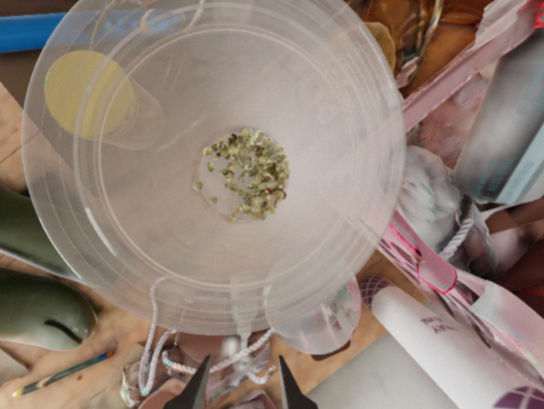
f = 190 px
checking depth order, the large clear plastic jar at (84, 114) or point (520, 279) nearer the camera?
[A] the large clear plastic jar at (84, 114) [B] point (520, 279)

A

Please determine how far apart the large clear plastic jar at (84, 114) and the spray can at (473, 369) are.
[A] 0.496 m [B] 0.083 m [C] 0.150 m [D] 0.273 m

D

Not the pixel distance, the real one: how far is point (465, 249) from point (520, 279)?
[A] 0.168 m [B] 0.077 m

B

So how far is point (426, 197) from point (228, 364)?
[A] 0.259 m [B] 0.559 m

A

